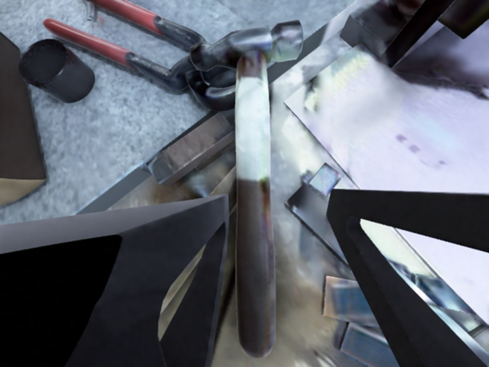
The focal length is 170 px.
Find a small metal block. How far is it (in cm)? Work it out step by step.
Pixel: (173, 160)
Opposite edges: (155, 179), (231, 126)
Span in pixels = √((231 - 155)² + (179 - 126)²) = 93 px
Actual span ≈ 7.3 cm
Distance from the camera = focal length × actual span / span in pixels = 170 × 7.3 / 93 = 13.3 cm
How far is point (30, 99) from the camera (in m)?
0.158
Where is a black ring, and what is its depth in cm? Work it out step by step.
Pixel: (69, 80)
Opposite edges: (45, 92), (69, 49)
Span in pixels = √((69 - 45)² + (92 - 49)²) = 49 px
Actual span ≈ 4.1 cm
Distance from the camera = focal length × actual span / span in pixels = 170 × 4.1 / 49 = 14.2 cm
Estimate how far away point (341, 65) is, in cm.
16.4
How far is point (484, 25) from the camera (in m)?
0.156
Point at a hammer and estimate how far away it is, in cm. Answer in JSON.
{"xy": [252, 66], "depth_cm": 11.0}
